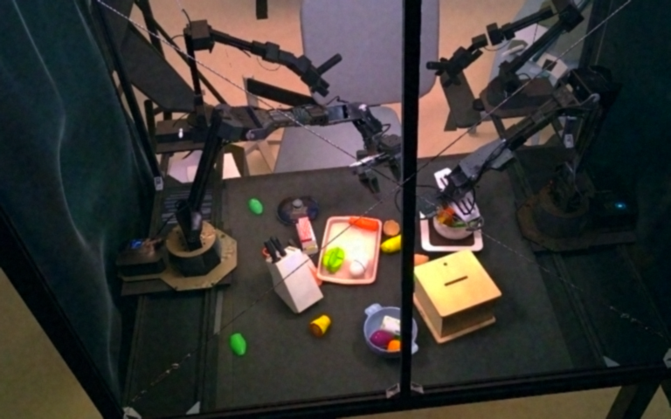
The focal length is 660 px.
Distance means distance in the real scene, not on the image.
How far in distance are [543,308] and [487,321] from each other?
0.14 metres

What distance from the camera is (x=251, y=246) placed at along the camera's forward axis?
5.716ft

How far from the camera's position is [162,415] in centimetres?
139.9

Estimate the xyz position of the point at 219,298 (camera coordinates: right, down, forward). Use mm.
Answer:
(-287, 220, 1630)

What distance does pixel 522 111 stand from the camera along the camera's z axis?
2.02m

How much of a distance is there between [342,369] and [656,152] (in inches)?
35.41

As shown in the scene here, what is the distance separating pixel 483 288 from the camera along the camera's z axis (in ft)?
4.80

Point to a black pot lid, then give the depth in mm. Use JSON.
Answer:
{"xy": [300, 202], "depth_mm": 1799}

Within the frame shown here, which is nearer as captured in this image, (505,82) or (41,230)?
(41,230)

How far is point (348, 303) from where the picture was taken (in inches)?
62.78

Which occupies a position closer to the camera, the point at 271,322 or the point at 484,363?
the point at 484,363

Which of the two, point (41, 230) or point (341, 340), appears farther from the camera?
point (341, 340)

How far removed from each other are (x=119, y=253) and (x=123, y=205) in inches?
5.70

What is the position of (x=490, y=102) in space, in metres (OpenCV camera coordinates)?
(0.483, -0.333, 2.045)

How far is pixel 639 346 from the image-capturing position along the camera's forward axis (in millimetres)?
1465

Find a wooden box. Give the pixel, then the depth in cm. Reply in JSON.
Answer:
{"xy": [450, 286], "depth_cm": 147.3}

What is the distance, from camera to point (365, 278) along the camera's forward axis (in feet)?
5.39

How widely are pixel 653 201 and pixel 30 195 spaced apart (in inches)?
51.73

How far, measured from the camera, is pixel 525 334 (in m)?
1.50
